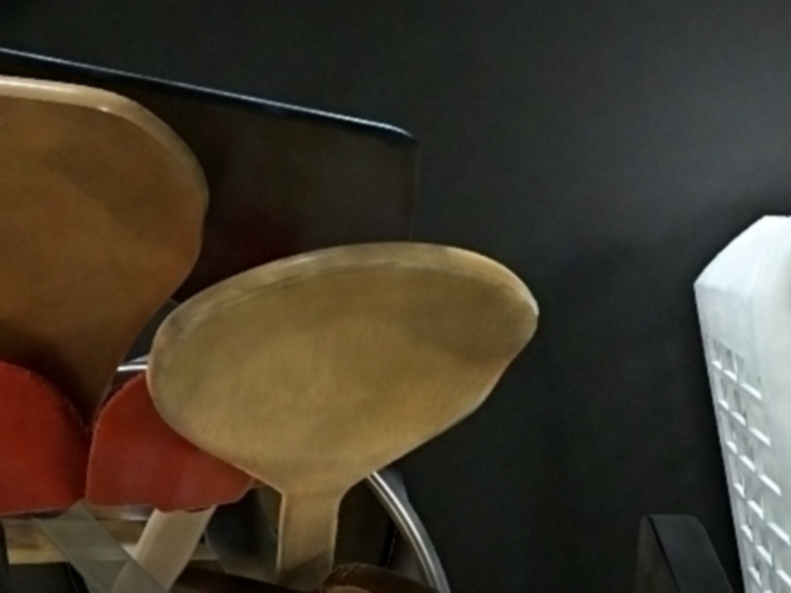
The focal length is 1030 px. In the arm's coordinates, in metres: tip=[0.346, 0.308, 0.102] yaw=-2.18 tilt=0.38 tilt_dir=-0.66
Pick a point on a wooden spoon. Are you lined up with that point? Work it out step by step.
Wooden spoon: at (310, 397)
Spot straight below the gripper: (338, 446)
Gap right in the image ~ -0.005 m
Gap up in the image ~ 0.012 m
Image right, in the arm's axes = (cos(yaw), sin(yaw)) = (cos(-2.18), sin(-2.18)) = (-0.572, -0.820)
Image up, in the arm's axes = (-sin(yaw), cos(yaw)) = (0.820, -0.572)
Move = gap right * image right + gap up * image up = -0.005 * (-0.572, -0.820) + 0.012 * (0.820, -0.572) = (0.013, -0.003) m
New position = tip + move = (0.346, 0.308) + (0.013, -0.003) = (0.359, 0.305) m
Distance to move = sqrt(0.013**2 + (-0.003)**2) = 0.013 m
Lined up (within 0.02 m)? 0.013 < 0.02, so yes
